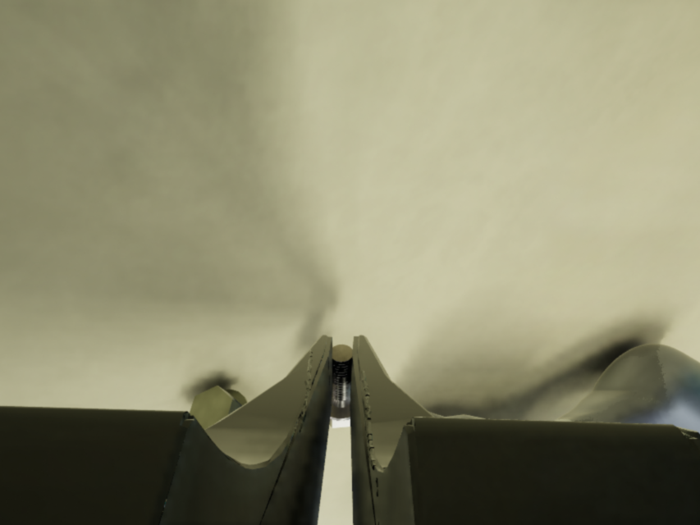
* **proximity winner the point at 47,506 vs the point at 538,294:** the point at 47,506
* **the point at 50,117 camera distance:** 10.2 cm
* **the point at 67,440–the point at 258,77 distance:** 8.5 cm
* **closer to viewer the point at 115,75 vs the point at 67,440:** the point at 67,440
* **the point at 258,77 range from camera:** 10.7 cm
